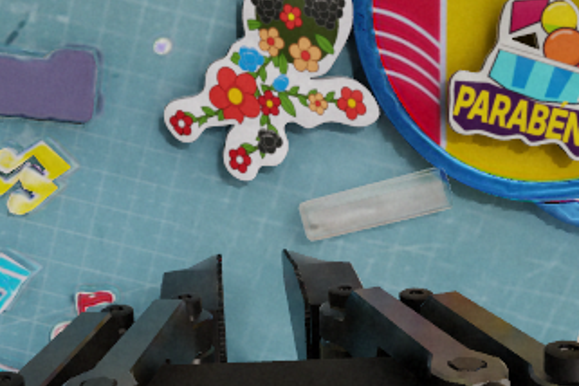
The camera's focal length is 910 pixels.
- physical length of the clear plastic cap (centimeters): 4.3
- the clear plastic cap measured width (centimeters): 1.2
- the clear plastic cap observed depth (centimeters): 25.6
